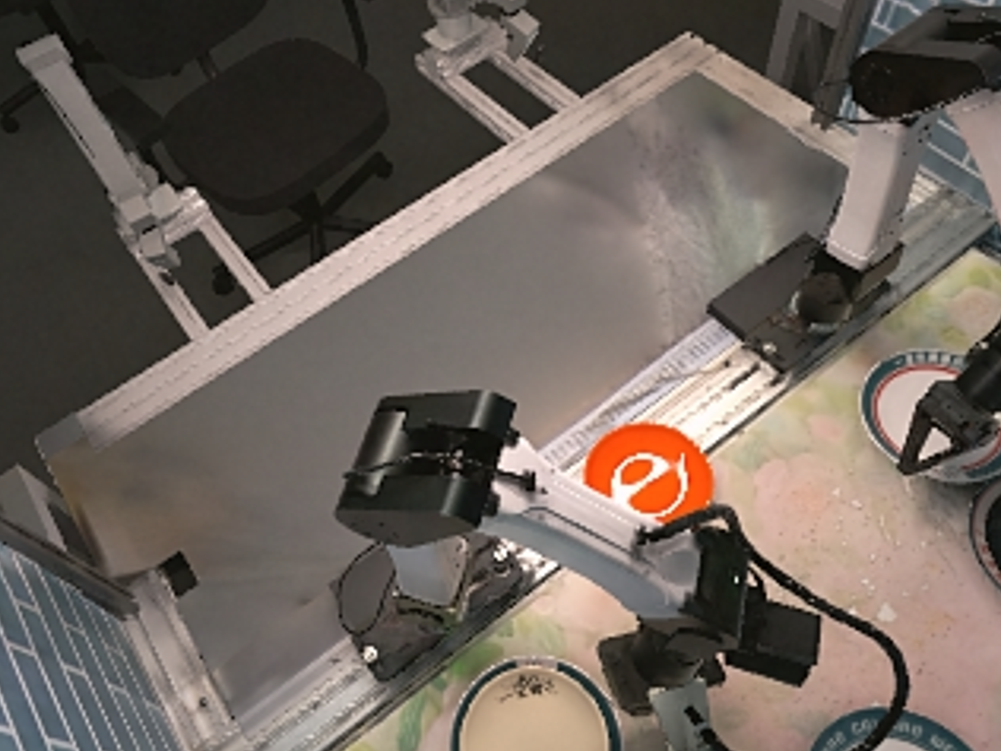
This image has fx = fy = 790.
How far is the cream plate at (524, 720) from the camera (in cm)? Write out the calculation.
Actual size ≈ 15.1 cm
Edges: (460, 746), (607, 746)
Apparent size = 607 - 460 = 147 px
Depth = focal length · actual size / apparent size = 790 · 15.1 / 147 = 81.1 cm
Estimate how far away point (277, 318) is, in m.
1.173
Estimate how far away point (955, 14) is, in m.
0.694
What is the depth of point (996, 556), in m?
0.846
